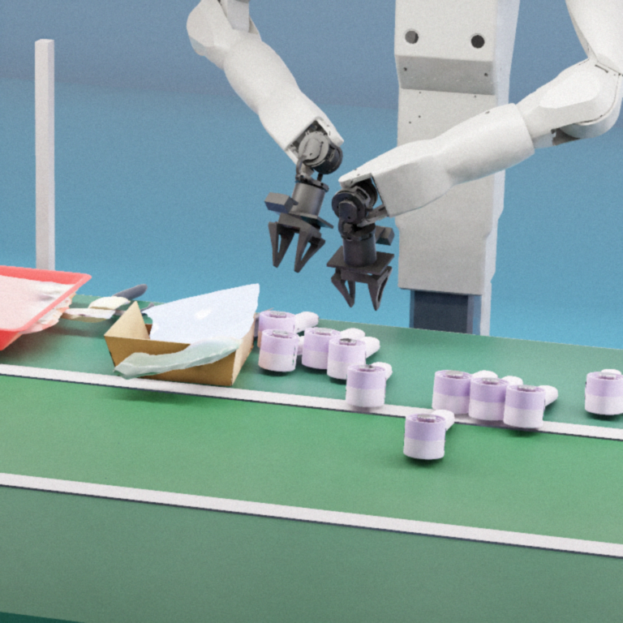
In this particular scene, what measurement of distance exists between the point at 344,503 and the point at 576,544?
1.182 feet

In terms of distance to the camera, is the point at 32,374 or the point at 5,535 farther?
the point at 32,374

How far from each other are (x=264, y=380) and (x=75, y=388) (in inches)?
12.52

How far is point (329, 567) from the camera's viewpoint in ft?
11.138

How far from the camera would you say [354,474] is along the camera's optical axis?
3.712 meters

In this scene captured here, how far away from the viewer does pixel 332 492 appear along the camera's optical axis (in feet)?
11.948

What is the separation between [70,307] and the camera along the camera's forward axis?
14.537 feet

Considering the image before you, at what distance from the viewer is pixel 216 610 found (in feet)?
10.694

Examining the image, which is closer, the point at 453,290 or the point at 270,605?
the point at 270,605

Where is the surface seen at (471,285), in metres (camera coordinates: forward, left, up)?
(4.531, -0.300, 0.048)

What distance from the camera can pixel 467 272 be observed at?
14.846ft

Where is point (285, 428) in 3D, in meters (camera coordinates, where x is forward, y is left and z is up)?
(3.883, 0.041, -0.188)

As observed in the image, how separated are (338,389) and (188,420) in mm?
289

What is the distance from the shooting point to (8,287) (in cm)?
435.4

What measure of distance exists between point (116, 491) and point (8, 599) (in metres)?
0.381

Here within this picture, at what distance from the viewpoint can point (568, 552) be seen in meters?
3.456

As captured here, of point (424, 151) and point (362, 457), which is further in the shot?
point (424, 151)
